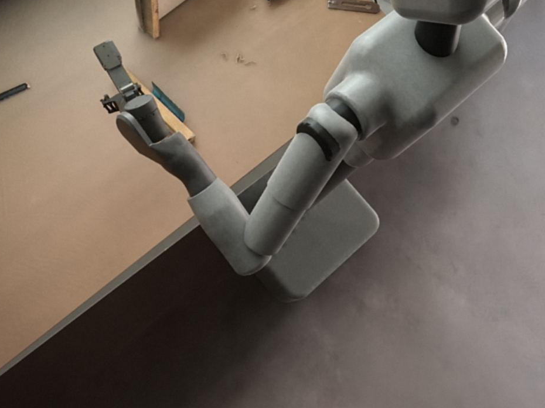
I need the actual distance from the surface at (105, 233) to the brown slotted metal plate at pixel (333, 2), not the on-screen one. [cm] 92.3 centimetres
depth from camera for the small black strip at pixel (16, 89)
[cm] 122.2 centimetres
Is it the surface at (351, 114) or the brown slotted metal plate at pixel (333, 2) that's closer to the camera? the surface at (351, 114)
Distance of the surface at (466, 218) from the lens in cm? 227.2 centimetres
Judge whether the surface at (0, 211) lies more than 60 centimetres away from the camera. yes
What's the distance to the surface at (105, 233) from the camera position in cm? 118.1 centimetres
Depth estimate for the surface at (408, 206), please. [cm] 223.2 centimetres
